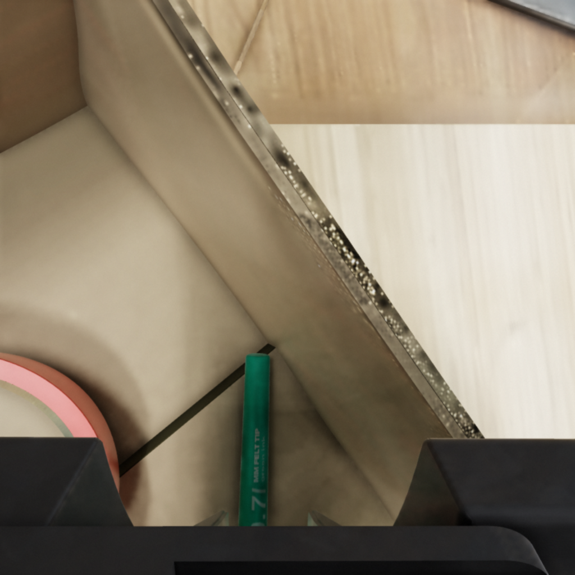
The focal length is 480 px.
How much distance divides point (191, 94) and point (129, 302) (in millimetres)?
93

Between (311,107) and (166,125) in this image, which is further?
(311,107)

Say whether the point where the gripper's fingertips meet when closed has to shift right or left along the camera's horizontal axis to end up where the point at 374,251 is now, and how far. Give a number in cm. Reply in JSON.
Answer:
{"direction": "right", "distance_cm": 4.5}

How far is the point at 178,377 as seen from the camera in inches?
6.62

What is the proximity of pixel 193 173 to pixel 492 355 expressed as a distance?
0.582 ft

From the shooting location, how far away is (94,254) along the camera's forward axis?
16.1 centimetres

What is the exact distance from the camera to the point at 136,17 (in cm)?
8.7

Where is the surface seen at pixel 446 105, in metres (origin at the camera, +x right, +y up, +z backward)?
(0.113, 0.129, -0.337)

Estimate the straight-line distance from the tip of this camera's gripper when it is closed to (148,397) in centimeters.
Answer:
5.7

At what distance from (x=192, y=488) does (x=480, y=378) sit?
0.14 meters

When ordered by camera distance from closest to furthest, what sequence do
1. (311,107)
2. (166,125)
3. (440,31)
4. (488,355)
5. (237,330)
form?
(166,125) < (237,330) < (488,355) < (311,107) < (440,31)

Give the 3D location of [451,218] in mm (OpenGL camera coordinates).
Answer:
(78, 33, -226)

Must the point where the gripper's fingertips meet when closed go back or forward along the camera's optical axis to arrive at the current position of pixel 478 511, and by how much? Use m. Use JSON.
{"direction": "back", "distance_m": 0.108}

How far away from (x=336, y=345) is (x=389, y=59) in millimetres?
274

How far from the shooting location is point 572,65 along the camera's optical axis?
38.3 cm

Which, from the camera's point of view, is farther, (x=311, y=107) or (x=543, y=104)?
(x=543, y=104)

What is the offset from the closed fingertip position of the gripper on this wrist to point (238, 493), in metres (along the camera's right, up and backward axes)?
(-0.012, -0.001, -0.023)

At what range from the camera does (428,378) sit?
0.09 metres

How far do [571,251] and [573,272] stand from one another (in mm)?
11

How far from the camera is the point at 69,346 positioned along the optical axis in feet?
0.51

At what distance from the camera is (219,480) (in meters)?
0.17

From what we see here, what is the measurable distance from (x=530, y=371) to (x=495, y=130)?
12.2cm

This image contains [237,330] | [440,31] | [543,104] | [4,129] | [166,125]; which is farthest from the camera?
[543,104]

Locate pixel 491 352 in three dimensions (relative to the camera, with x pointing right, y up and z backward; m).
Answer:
(0.099, -0.031, -0.231)

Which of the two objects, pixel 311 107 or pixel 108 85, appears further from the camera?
pixel 311 107

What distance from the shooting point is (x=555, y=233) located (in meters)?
0.25

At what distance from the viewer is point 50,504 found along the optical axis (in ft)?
0.13
